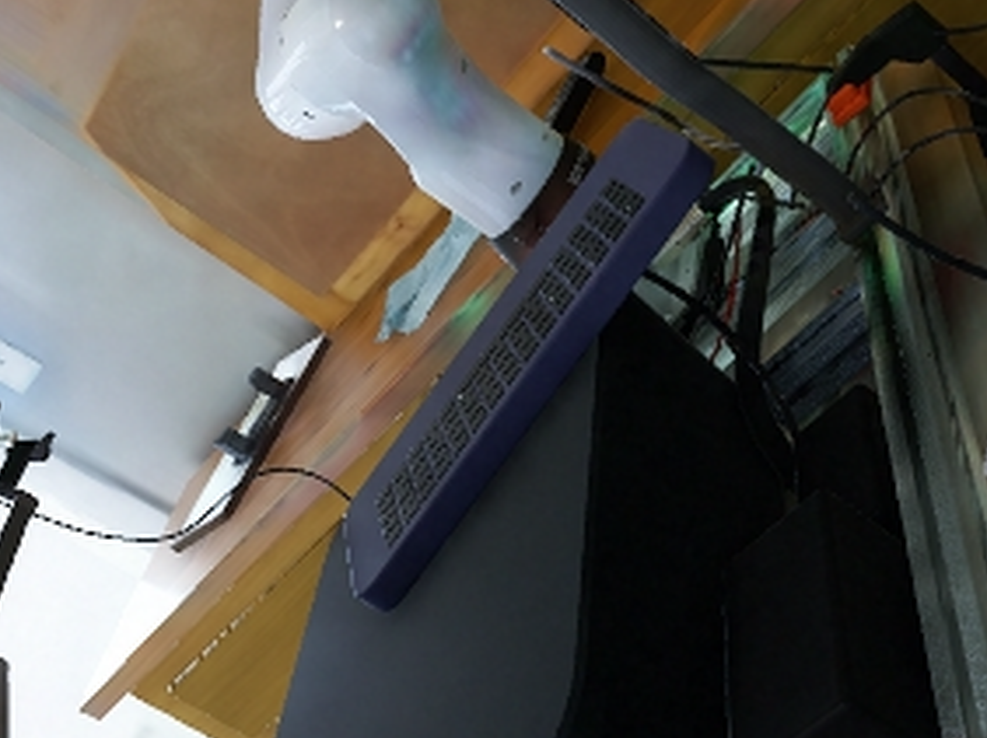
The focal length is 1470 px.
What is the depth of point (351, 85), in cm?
116.2
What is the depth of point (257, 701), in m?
2.017
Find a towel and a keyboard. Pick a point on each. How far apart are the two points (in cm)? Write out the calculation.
Towel: at (418, 292), depth ≈ 171.9 cm
Keyboard: at (397, 498), depth ≈ 100.8 cm
Difference across the image ≈ 22.1 cm
Depth difference = 171.9 − 100.8 = 71.1 cm
Distance = √(difference across the image² + depth difference²) = √(22.1² + 71.1²) = 74.5 cm
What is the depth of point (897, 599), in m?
0.769
